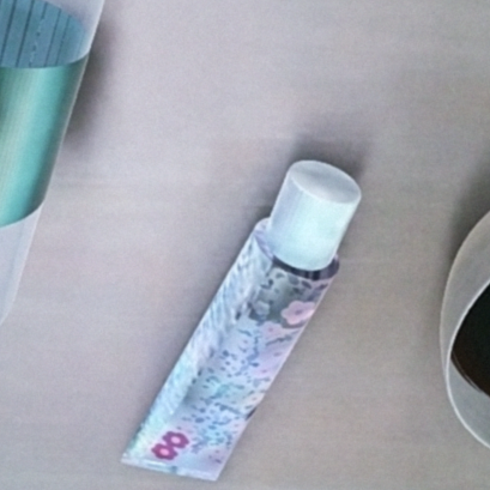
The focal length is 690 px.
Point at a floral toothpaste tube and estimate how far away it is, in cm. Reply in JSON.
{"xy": [259, 344], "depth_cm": 26.0}
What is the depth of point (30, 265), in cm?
27.7
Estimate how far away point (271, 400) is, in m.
0.314
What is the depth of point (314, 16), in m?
0.230
